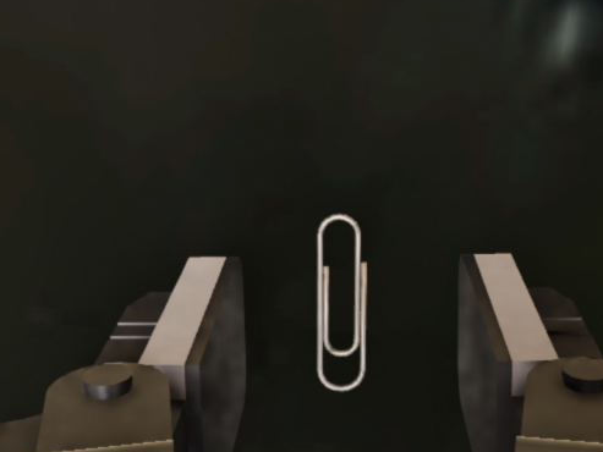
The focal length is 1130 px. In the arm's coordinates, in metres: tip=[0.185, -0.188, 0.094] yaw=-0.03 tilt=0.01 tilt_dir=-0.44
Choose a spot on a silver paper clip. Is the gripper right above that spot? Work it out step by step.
Silver paper clip: at (321, 291)
Going straight down, the gripper lands at: (350, 292)
Gap right in the image: about -0.004 m
Gap up in the image: about 0.002 m
Image right, in the arm's axes = (cos(yaw), sin(yaw)) = (cos(-0.03), sin(-0.03)) = (1.000, -0.030)
Image up, in the arm's axes = (-sin(yaw), cos(yaw)) = (0.030, 1.000)
Move = gap right * image right + gap up * image up = -0.004 * (1.000, -0.030) + 0.002 * (0.030, 1.000) = (-0.004, 0.002) m
Goal = tip + move = (0.185, -0.188) + (-0.004, 0.002) = (0.181, -0.186) m
Length of the move = sqrt((-0.004)^2 + 0.002^2) = 0.004 m
Lined up (within 0.02 m)? 0.004 < 0.02, so yes
